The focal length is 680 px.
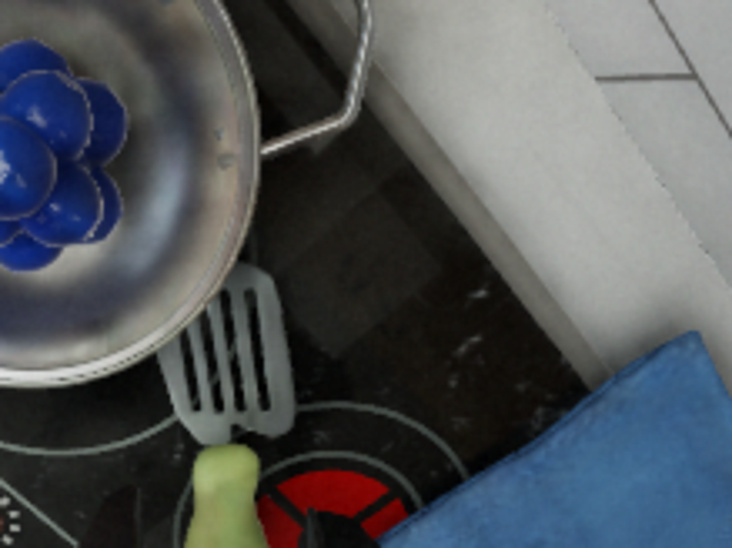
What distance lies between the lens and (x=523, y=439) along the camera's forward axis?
0.204 m

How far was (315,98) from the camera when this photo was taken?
0.167 meters

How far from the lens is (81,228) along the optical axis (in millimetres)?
132

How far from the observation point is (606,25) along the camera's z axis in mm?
165

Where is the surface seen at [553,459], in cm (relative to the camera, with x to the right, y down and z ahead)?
(4.7, 5.3, 20.0)

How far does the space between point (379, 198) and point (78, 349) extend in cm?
8.1

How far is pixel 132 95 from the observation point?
0.500 ft

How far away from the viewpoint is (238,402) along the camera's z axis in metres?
0.181

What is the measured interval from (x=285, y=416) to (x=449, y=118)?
0.084m

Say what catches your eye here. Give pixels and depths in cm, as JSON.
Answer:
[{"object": "blue cloth", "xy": [656, 529], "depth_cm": 21.2}, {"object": "blue toy grapes", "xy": [31, 208], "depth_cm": 12.3}]

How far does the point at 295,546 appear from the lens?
0.646 ft

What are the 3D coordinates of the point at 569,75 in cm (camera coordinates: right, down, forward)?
(4.2, -4.4, 18.5)

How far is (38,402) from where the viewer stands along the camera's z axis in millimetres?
167
